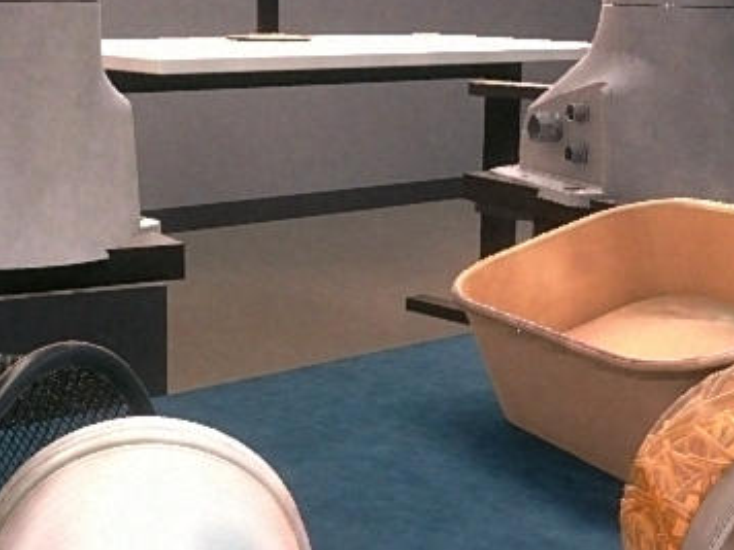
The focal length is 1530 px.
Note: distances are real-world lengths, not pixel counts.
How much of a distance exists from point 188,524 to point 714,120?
32.35 inches

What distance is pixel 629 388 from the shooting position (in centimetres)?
49.0

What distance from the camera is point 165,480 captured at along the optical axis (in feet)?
1.023

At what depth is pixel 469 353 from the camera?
0.701 meters

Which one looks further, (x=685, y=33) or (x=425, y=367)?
(x=685, y=33)

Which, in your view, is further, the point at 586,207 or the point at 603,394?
the point at 586,207

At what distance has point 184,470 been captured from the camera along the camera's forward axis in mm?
317

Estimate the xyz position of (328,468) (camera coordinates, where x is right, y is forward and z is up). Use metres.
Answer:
(-0.013, 0.533, -0.068)

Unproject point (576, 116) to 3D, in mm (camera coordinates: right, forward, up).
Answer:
(150, 1091, 114)

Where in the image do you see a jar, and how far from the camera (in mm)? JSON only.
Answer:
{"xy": [666, 495], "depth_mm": 345}

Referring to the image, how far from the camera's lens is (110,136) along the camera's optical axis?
856mm

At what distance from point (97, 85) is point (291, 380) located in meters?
0.274

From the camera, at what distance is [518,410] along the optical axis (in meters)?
0.578

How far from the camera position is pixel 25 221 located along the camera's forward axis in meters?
0.808

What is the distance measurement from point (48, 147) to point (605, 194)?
42.3cm

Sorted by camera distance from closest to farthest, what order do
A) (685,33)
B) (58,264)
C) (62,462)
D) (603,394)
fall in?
(62,462) → (603,394) → (58,264) → (685,33)

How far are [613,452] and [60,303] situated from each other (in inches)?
15.44

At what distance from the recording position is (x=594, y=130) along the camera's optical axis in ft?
3.567
